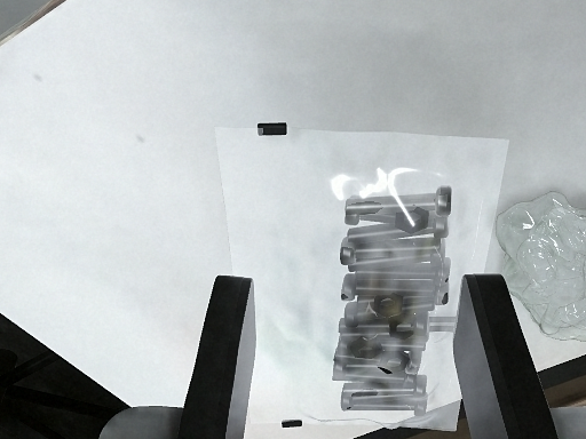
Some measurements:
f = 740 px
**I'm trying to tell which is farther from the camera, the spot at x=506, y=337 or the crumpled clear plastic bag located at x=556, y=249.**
crumpled clear plastic bag located at x=556, y=249

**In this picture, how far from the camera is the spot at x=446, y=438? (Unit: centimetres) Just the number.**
60

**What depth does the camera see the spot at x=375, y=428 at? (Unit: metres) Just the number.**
0.44

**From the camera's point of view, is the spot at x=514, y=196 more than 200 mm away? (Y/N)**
Y

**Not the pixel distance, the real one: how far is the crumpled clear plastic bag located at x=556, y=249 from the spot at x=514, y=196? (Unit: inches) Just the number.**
1

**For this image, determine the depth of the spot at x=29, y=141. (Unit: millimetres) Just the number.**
304

